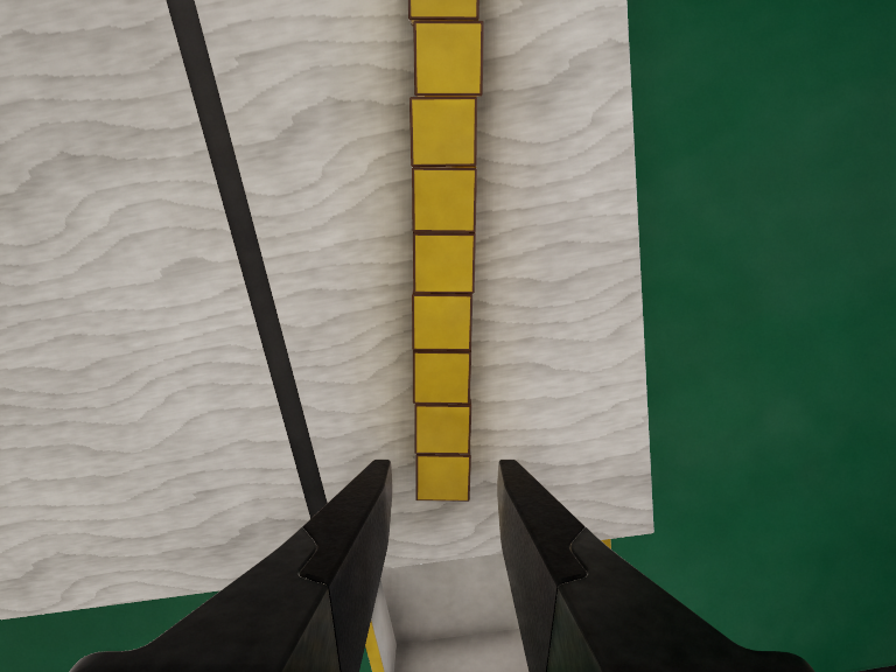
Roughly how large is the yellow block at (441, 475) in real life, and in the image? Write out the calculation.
Real span ~ 1.4 cm
Edge pixels: (415, 475), (470, 475)
Apparent span = 470 - 415 = 55 px
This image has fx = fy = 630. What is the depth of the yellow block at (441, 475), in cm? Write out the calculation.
Distance from the camera = focal length * real span / apparent span = 630 * 1.4 / 55 = 16.0 cm
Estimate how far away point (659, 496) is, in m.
0.288
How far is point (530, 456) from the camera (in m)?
0.176
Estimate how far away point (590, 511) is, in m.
0.183
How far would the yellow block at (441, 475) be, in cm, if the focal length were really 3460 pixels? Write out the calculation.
Distance from the camera = focal length * real span / apparent span = 3460 * 1.4 / 55 = 88.1 cm
